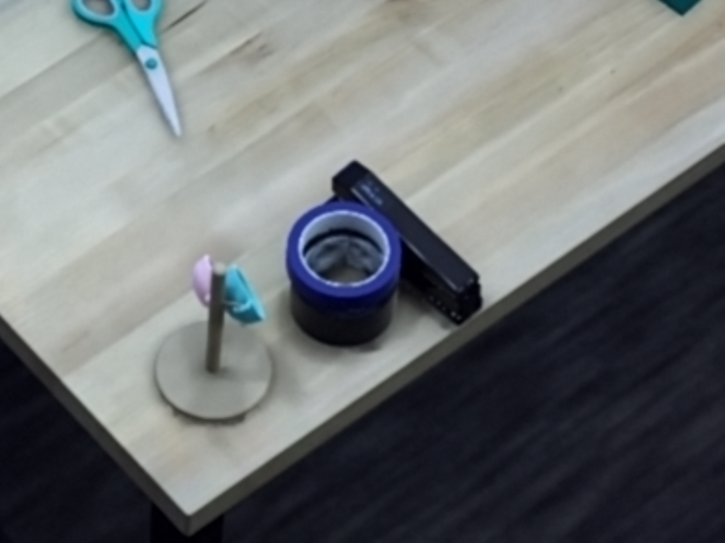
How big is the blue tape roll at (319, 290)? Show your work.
Real size: about 10.1 cm
Edges: (286, 256), (400, 256)
Apparent size = 400 - 286 = 114 px
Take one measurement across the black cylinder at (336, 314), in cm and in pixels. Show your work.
Real size: about 9.1 cm
Edges: (292, 317), (394, 312)
Apparent size = sqrt((394 - 292)^2 + (317 - 312)^2) = 102 px
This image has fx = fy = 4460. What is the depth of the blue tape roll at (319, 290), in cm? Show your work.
Depth = focal length * real size / apparent size = 4460 * 10.1 / 114 = 395.1 cm
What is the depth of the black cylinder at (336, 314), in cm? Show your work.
Depth = focal length * real size / apparent size = 4460 * 9.1 / 102 = 397.9 cm
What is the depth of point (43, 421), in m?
4.897
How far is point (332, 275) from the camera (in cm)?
399.9
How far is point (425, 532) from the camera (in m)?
4.825
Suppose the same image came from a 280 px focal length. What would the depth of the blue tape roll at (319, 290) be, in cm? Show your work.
Depth = focal length * real size / apparent size = 280 * 10.1 / 114 = 24.8 cm
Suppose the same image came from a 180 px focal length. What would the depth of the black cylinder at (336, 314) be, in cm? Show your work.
Depth = focal length * real size / apparent size = 180 * 9.1 / 102 = 16.1 cm
